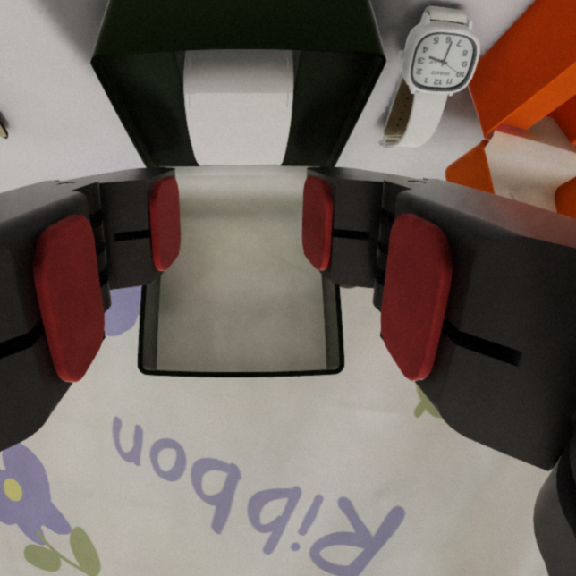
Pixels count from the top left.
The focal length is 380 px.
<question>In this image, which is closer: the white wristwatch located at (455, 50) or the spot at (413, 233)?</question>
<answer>the spot at (413, 233)</answer>
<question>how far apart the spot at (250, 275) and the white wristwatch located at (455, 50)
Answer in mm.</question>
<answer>161 mm</answer>
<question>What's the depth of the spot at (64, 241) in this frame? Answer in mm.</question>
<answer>66 mm</answer>
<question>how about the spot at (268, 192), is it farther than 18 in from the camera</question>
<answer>no</answer>
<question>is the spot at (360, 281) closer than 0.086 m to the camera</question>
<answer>no</answer>
